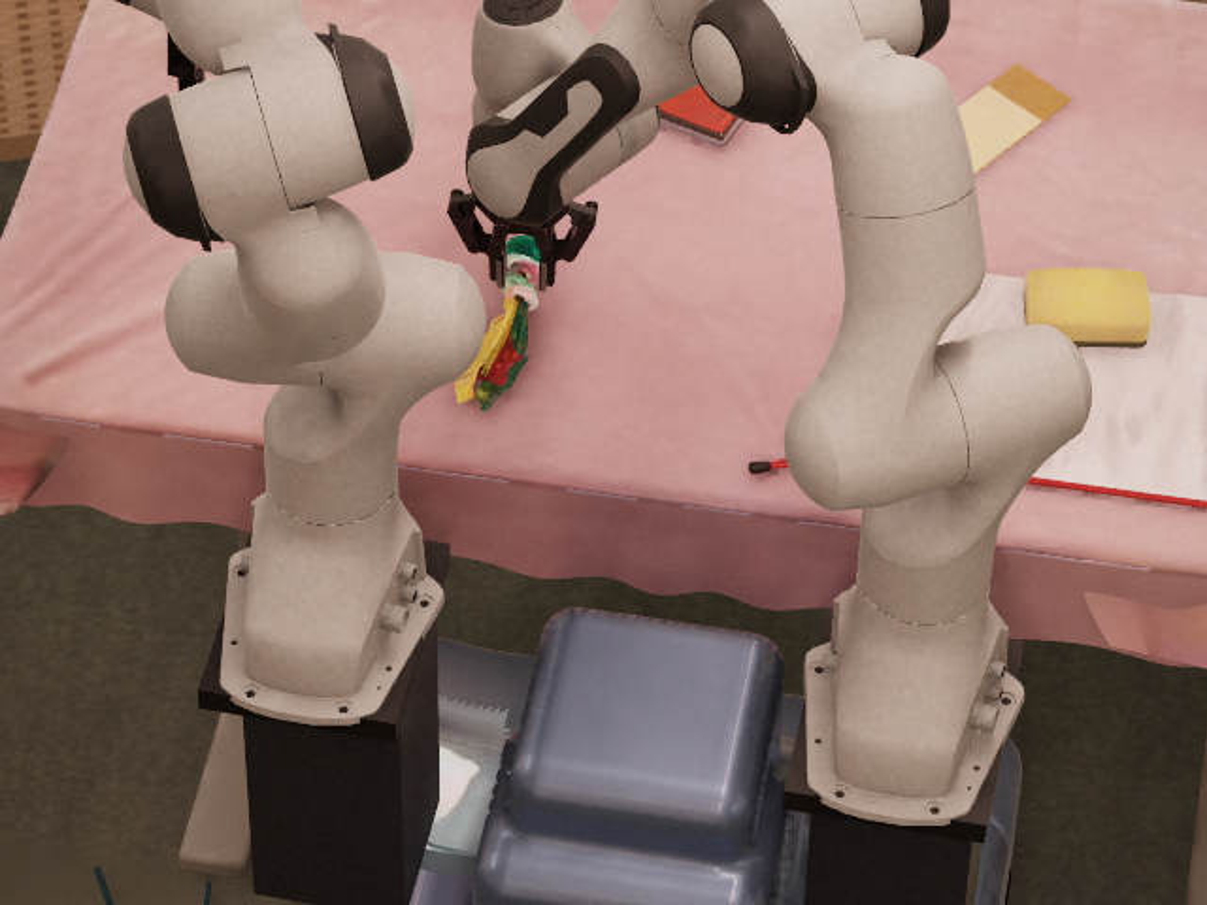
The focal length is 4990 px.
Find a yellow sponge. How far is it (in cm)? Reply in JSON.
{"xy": [1123, 313], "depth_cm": 448.5}
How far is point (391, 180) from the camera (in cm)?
462.1
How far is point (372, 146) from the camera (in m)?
3.69
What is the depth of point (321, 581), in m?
4.15
